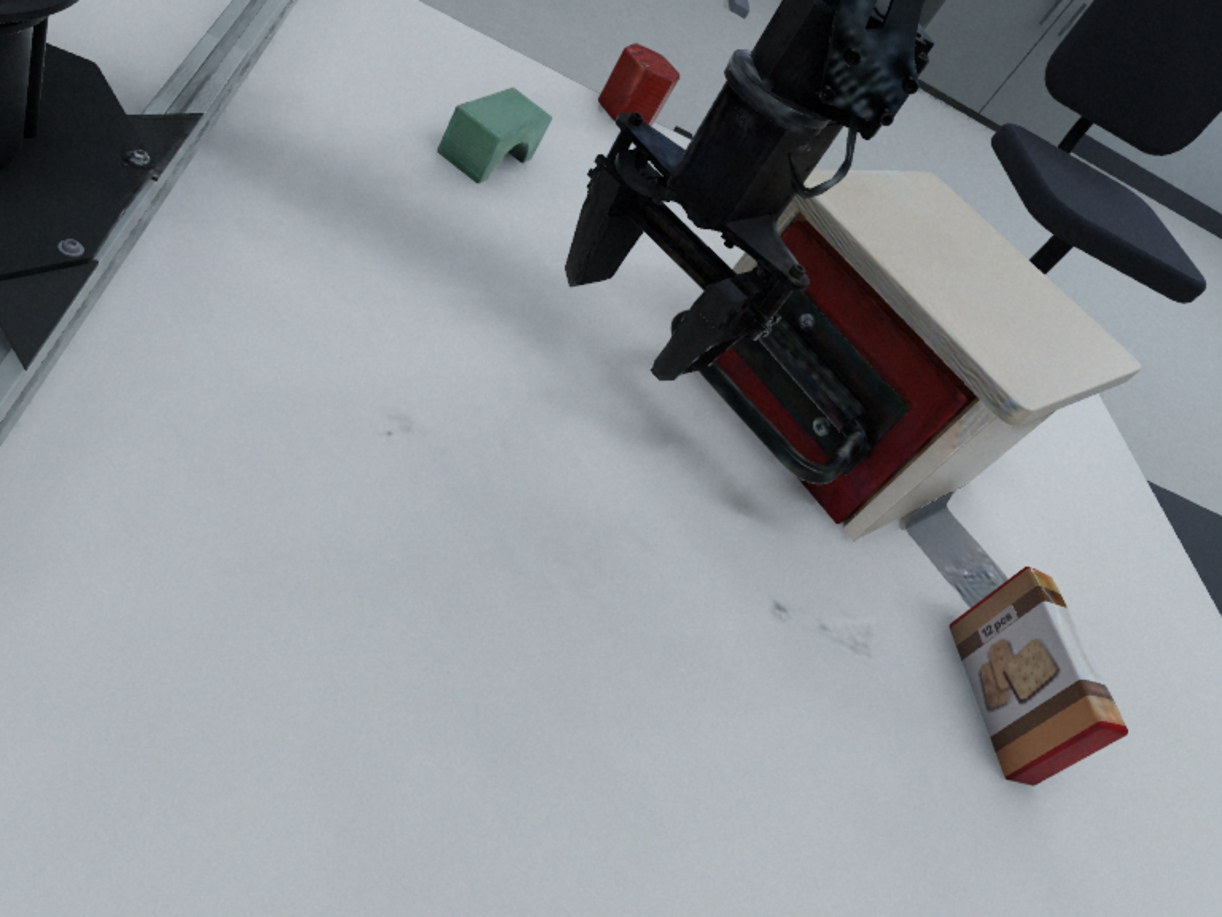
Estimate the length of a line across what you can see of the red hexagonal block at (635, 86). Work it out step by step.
True span ≈ 4.1 cm
Opposite edges: (611, 73), (665, 102)
Span in the image = √((665 − 611)² + (102 − 73)²) = 61 px
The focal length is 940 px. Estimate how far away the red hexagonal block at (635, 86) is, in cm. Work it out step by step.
Depth = focal length × true span ÷ span in the image = 940 × 4.1 ÷ 61 = 63.2 cm
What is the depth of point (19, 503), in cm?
27.3
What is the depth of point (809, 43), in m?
0.300
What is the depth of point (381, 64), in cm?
54.4
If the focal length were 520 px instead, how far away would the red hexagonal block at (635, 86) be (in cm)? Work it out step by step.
Depth = focal length × true span ÷ span in the image = 520 × 4.1 ÷ 61 = 35.0 cm
